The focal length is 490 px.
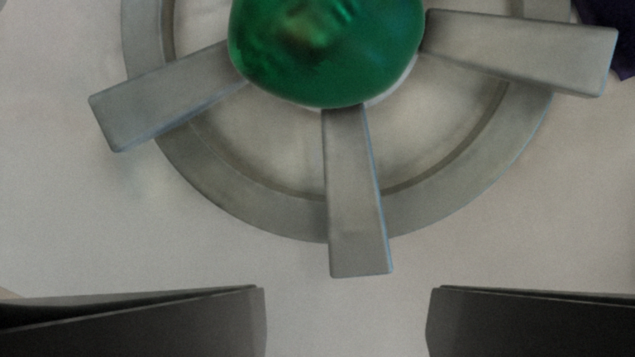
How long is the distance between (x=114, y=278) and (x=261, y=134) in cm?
7.1

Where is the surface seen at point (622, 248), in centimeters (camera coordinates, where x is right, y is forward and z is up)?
(9.2, 14.9, -2.1)

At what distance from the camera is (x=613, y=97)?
5.68 inches

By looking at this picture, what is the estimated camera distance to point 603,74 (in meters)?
0.122

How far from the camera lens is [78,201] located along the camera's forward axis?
16.5cm

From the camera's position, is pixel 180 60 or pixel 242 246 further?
pixel 242 246

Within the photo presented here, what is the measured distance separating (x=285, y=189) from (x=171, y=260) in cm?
4.7

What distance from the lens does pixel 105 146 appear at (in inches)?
6.37

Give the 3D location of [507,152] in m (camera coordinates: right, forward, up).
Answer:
(0.054, 0.141, 0.007)

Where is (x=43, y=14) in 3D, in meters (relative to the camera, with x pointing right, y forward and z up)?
(-0.088, 0.159, 0.053)

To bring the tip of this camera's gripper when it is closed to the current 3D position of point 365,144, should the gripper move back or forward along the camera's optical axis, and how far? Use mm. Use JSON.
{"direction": "forward", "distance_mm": 44}

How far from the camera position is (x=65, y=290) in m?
0.169

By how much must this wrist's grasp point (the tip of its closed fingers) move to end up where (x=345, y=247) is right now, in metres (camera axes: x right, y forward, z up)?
(0.002, 0.047, 0.004)

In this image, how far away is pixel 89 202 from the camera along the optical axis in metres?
0.165

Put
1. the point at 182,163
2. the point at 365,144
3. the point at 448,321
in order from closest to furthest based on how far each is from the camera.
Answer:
the point at 448,321 < the point at 365,144 < the point at 182,163

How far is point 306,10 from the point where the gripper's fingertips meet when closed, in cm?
5.7

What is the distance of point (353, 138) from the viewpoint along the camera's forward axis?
0.130m

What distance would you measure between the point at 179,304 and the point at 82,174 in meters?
0.144

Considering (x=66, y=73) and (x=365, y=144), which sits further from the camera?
(x=66, y=73)

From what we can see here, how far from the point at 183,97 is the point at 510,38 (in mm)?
86

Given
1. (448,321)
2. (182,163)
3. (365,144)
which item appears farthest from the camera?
(182,163)

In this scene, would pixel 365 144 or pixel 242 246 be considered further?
pixel 242 246

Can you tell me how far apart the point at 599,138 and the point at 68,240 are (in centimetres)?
17.2

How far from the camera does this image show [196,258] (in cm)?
16.3

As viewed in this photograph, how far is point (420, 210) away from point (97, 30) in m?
0.116

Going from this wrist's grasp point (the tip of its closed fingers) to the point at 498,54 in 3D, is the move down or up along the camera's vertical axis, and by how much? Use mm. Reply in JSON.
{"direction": "up", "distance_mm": 54}

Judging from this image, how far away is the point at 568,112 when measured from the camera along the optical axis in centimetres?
14.6
